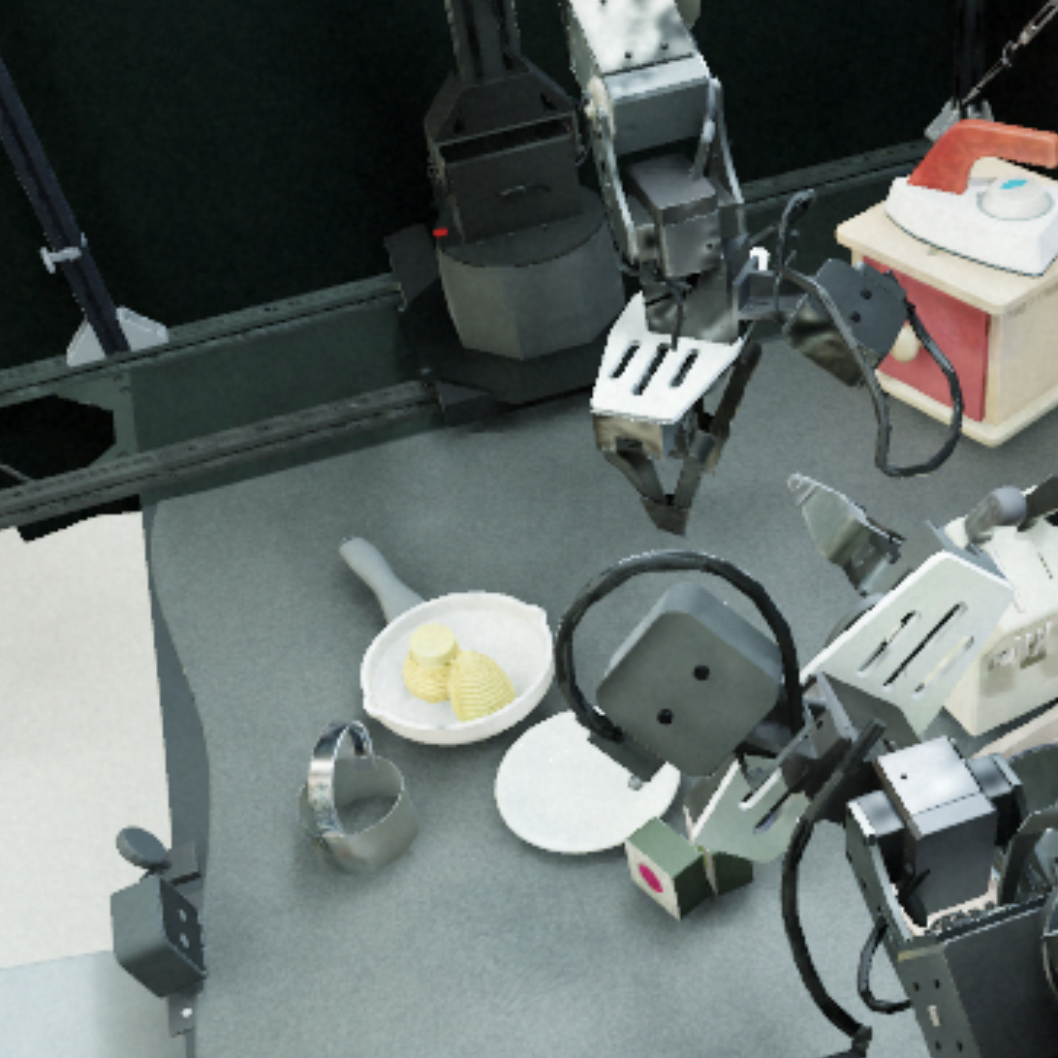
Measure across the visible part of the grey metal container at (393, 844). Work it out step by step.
Actual span ~ 5.7 cm
Opposite edges: (302, 823), (400, 774)
Span in the image = sqrt((400 - 302)**2 + (823 - 774)**2) = 110 px
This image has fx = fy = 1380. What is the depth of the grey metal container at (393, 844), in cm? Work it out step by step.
Distance = focal length * actual span / span in the image = 1380 * 5.7 / 110 = 71.5 cm
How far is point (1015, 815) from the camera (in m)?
0.454
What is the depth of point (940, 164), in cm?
90.2
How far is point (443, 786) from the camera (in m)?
0.778
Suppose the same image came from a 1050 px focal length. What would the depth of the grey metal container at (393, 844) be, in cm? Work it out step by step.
Distance = focal length * actual span / span in the image = 1050 * 5.7 / 110 = 54.4 cm
